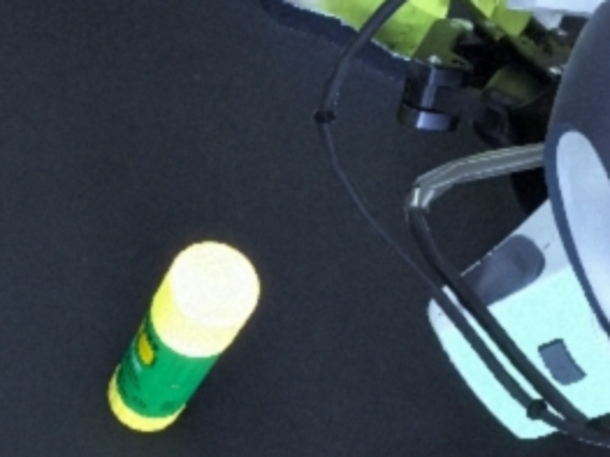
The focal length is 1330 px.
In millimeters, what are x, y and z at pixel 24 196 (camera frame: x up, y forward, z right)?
(13, 561, -116)

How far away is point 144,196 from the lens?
1.897 ft

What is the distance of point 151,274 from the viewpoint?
563 millimetres

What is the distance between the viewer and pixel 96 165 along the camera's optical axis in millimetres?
577

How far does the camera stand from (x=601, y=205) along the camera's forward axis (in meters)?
0.310

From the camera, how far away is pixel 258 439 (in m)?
0.544

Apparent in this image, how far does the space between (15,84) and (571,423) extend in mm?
316

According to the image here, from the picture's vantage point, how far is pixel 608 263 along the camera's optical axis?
0.321 meters

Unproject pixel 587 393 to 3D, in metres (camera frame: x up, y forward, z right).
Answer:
(-0.055, 0.439, 0.094)

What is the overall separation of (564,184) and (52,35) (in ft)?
1.075

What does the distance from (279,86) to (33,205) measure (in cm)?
13.3

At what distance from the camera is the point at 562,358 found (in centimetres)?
42.6

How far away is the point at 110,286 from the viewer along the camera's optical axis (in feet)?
1.819

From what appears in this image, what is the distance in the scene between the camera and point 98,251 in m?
0.560

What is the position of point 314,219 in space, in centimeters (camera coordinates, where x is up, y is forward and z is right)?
(0.4, 60.0, 0.4)

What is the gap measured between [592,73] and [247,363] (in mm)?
285
